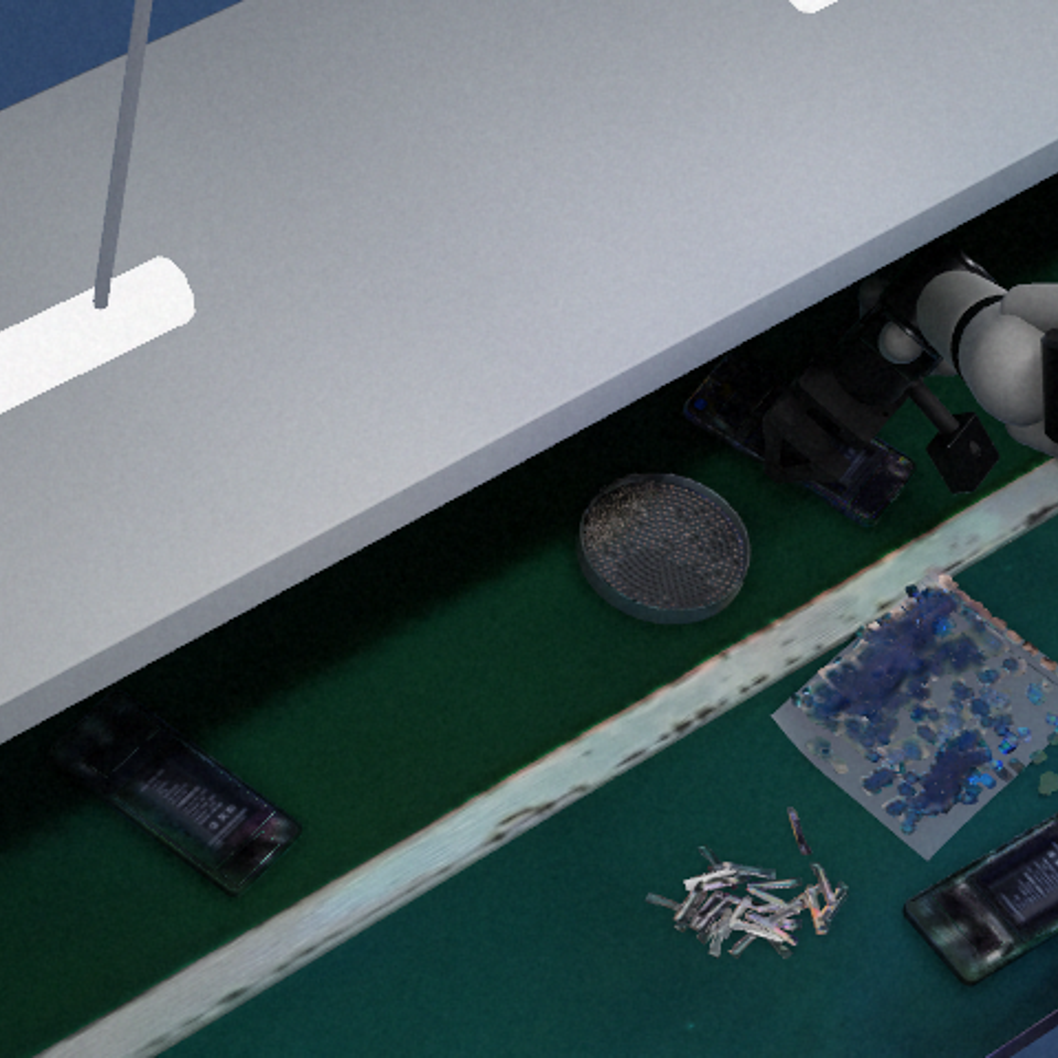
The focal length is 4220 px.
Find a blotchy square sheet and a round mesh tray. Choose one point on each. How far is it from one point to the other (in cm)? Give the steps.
Blotchy square sheet: at (904, 695), depth ≈ 288.5 cm
Round mesh tray: at (657, 536), depth ≈ 291.7 cm
Gap in the image plane ≈ 20.0 cm
Depth gap = 291.7 - 288.5 = 3.2 cm
Distance = √(gap in the image plane² + depth gap²) = √(20.0² + 3.2²) = 20.3 cm
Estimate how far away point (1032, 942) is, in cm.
277.8
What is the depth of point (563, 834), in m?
2.771
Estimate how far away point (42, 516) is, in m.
2.298
